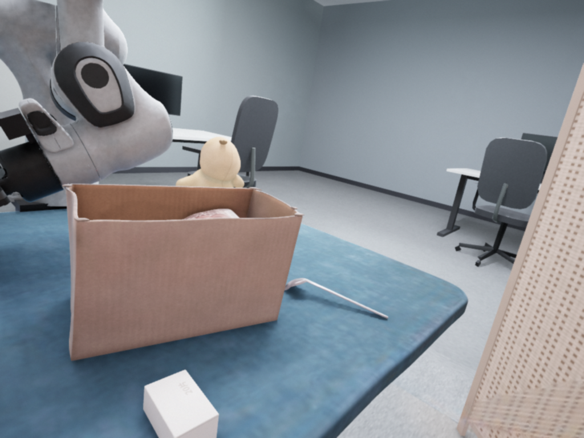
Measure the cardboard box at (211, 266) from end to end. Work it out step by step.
Physical size ~ 23.0 cm
Opposite edges: (70, 272), (290, 263)
Size in the image = sqrt((290 - 70)**2 + (272 - 263)**2) = 220 px
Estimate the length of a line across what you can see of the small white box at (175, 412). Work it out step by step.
Physical size ~ 4.8 cm
Opposite edges: (151, 423), (208, 400)
Size in the image = sqrt((208 - 151)**2 + (423 - 400)**2) = 61 px
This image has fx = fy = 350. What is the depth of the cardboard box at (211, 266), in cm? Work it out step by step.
Depth = focal length * physical size / size in the image = 350 * 23.0 / 220 = 36.6 cm
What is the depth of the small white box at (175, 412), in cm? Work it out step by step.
Depth = focal length * physical size / size in the image = 350 * 4.8 / 61 = 27.5 cm
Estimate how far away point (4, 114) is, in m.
0.45
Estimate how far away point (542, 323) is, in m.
1.00
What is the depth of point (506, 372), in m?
1.11
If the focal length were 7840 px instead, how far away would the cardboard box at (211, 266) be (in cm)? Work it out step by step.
Depth = focal length * physical size / size in the image = 7840 * 23.0 / 220 = 819.6 cm
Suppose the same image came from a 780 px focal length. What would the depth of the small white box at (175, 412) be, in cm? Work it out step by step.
Depth = focal length * physical size / size in the image = 780 * 4.8 / 61 = 61.4 cm
